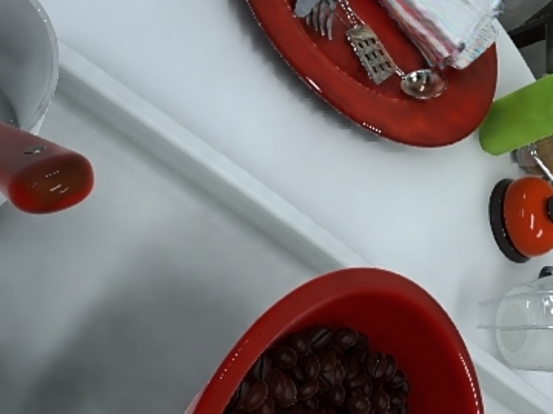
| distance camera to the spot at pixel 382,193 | 37.4 cm. |
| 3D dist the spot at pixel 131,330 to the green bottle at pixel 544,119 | 32.4 cm. |
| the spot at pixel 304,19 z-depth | 37.2 cm. |
